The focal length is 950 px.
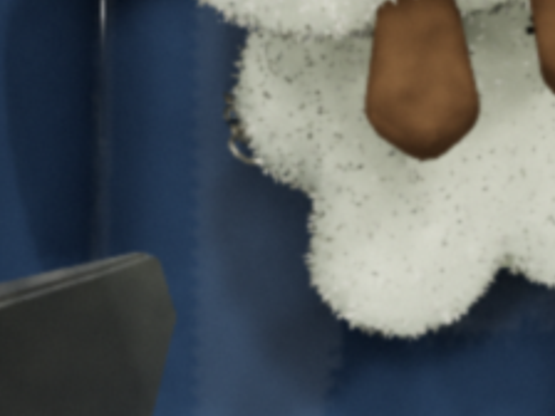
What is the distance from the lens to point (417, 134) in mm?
126

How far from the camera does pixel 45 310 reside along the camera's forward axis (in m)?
0.084

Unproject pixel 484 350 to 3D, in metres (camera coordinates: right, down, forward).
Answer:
(0.044, 0.030, 0.196)

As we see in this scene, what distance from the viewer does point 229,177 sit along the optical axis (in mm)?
213

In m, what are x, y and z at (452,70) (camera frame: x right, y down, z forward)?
(0.024, -0.019, 0.126)

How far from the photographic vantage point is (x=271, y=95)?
0.172m

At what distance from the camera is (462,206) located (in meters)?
0.159

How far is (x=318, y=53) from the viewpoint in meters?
0.167

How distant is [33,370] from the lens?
0.270ft

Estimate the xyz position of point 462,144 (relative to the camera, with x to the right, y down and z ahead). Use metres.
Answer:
(0.031, -0.011, 0.158)

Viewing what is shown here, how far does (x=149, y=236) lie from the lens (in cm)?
21.4

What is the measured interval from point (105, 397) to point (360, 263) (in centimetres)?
7.4

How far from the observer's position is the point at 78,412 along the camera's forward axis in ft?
0.300
